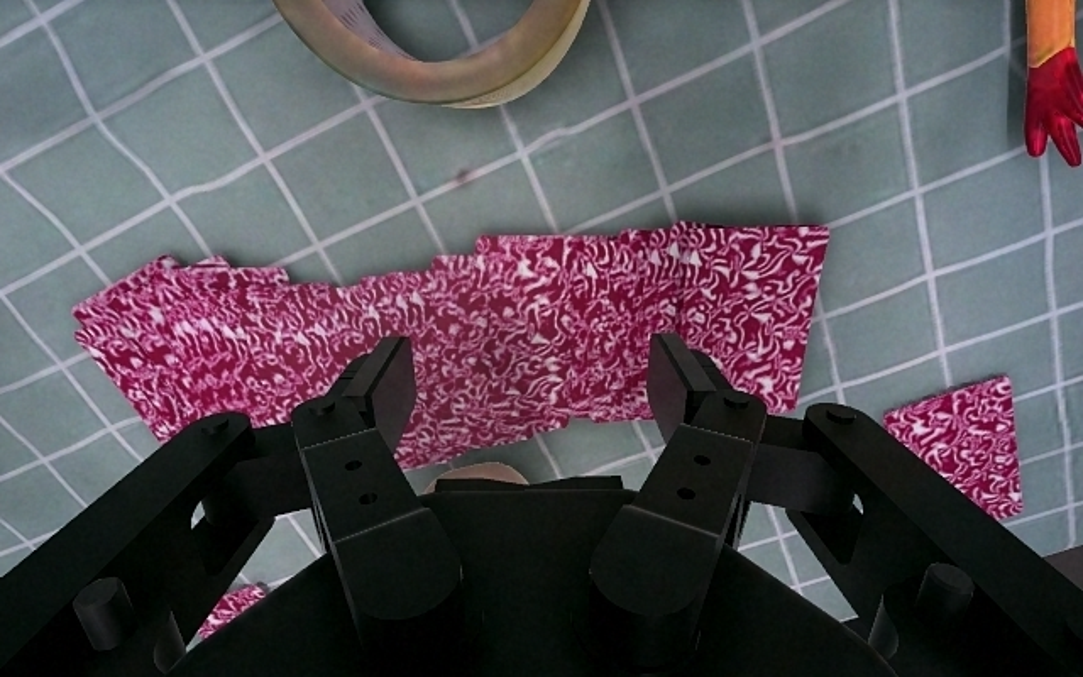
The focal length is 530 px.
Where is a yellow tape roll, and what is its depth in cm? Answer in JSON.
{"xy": [357, 61], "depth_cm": 15.6}
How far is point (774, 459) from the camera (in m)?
0.104
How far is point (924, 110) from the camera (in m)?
0.205
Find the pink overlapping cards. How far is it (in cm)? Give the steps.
Pixel: (596, 364)
Opposite edges: (611, 237), (613, 421)
Size in pixels = sqrt((613 - 611)^2 + (421 - 237)^2) = 184 px
Physical size ≈ 8.7 cm
Depth = focal length * physical size / size in pixels = 530 * 8.7 / 184 = 25.1 cm
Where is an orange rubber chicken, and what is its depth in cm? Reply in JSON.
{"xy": [1050, 97], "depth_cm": 18.2}
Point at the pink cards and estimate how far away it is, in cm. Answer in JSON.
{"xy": [180, 310], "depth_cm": 23.3}
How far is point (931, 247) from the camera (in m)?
0.227
